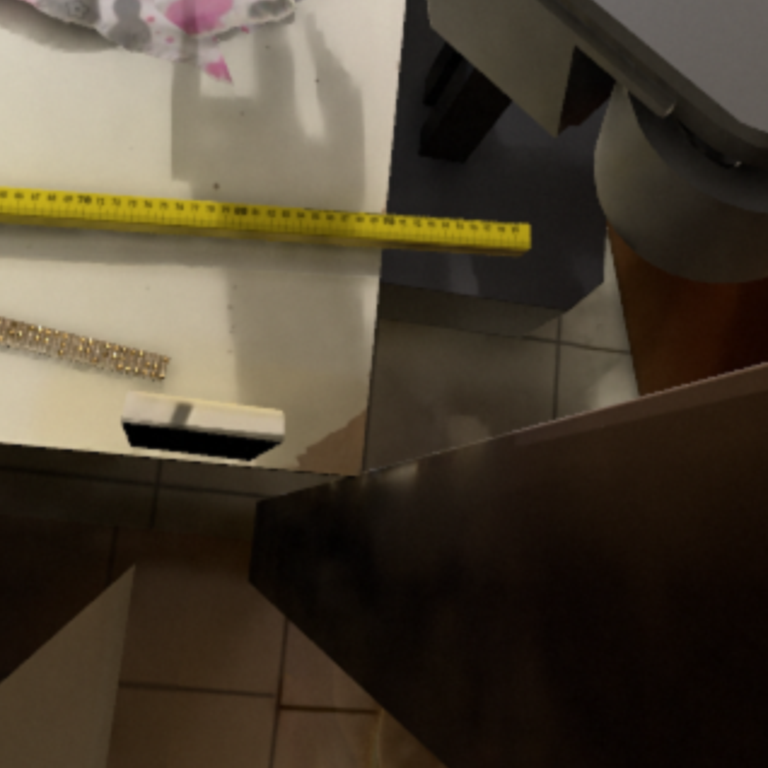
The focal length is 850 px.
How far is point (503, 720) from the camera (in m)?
0.312
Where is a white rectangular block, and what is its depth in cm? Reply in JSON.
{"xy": [240, 426], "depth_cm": 35.9}
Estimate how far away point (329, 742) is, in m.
1.477
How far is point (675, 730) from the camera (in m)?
0.208
